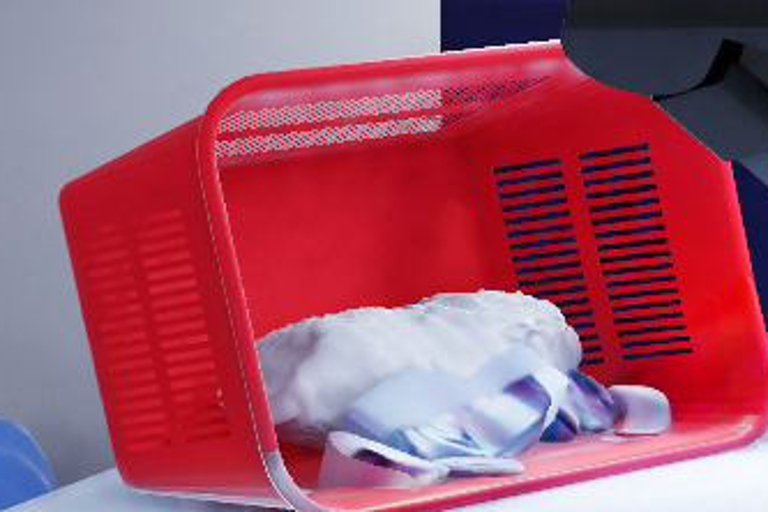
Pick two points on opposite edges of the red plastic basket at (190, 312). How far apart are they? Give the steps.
Real span: about 34.4 cm
Edge pixels: (370, 60), (463, 507)
Span in pixels = sqrt((463 - 370)^2 + (507 - 60)^2) = 457 px
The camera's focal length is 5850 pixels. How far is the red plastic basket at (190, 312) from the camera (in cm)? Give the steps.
Depth = focal length * real span / span in pixels = 5850 * 34.4 / 457 = 440.4 cm
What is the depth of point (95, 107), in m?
5.47
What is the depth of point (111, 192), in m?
4.40
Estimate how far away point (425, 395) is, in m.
4.52
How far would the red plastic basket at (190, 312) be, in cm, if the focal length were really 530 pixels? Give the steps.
Depth = focal length * real span / span in pixels = 530 * 34.4 / 457 = 39.9 cm
